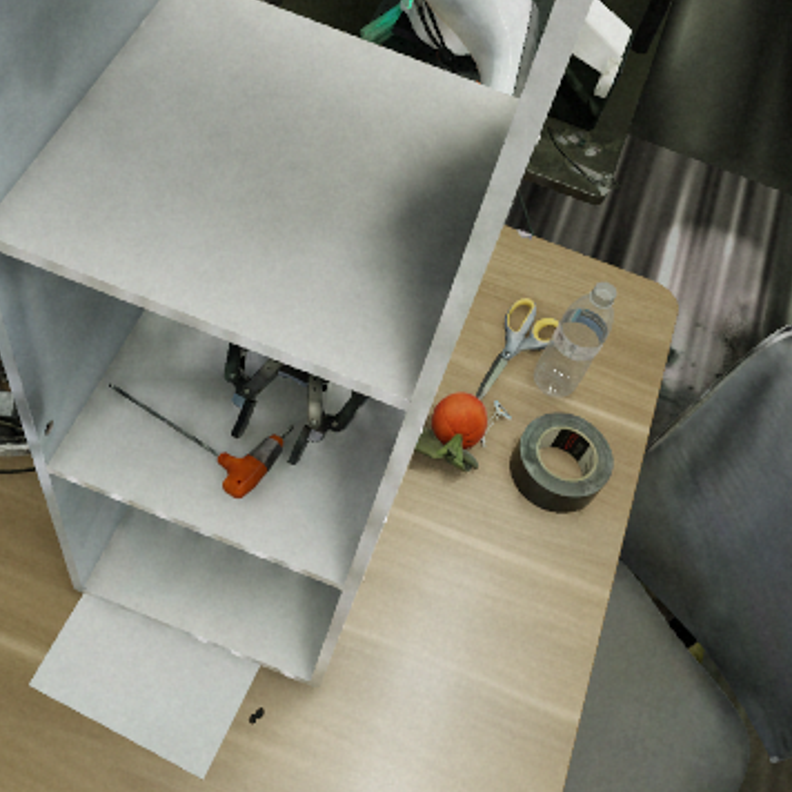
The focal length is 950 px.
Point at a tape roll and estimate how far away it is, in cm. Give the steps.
Pixel: (575, 492)
Edge pixels: (525, 427), (596, 498)
Span in pixels = sqrt((596 - 525)^2 + (498 - 427)^2) = 100 px
Real span: about 13.1 cm
Distance = focal length * real span / span in pixels = 950 * 13.1 / 100 = 124.5 cm
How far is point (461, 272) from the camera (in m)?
0.47
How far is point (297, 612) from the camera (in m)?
1.13
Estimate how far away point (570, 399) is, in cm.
135.9
